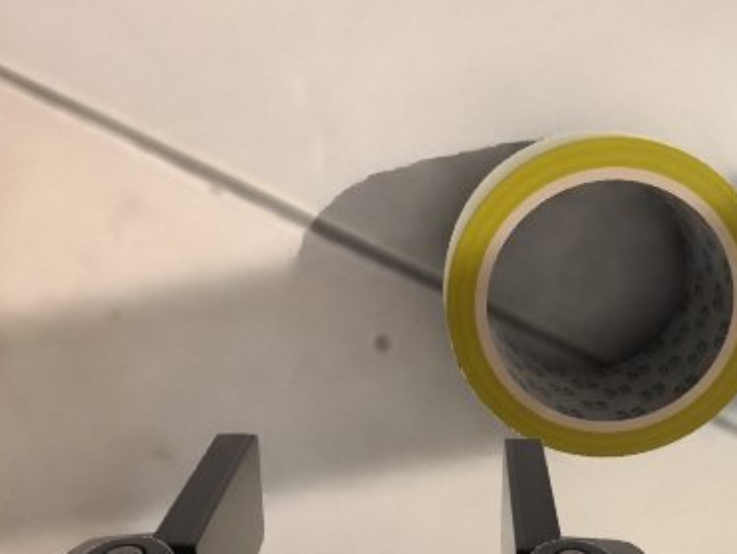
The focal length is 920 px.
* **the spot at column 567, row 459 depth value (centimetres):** 33.0
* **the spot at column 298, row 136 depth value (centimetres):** 32.0
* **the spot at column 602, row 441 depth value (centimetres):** 27.0
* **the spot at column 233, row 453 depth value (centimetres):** 15.2
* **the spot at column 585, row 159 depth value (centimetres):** 25.6
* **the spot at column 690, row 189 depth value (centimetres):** 25.5
